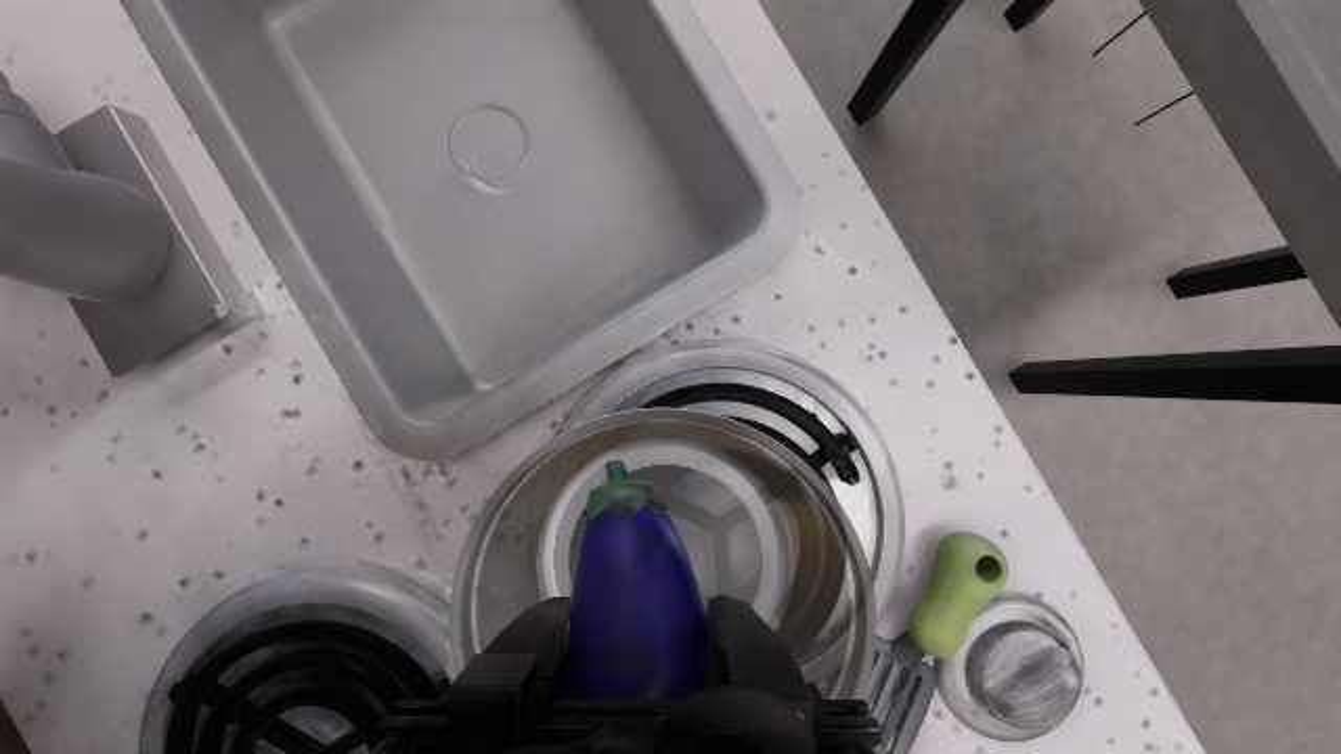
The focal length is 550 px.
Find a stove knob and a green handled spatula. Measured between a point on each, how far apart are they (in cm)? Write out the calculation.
Stove knob: pixel (1034, 664), depth ≈ 19.4 cm
Green handled spatula: pixel (950, 602), depth ≈ 18.9 cm
Difference in the image plane ≈ 4.0 cm
Depth difference = 19.4 − 18.9 = 0.5 cm
Total distance = √(difference in the image plane² + depth difference²) = √(4.0² + 0.5²) = 4.0 cm
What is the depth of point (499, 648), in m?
0.125
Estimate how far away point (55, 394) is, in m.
0.211
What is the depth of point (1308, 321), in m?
0.808
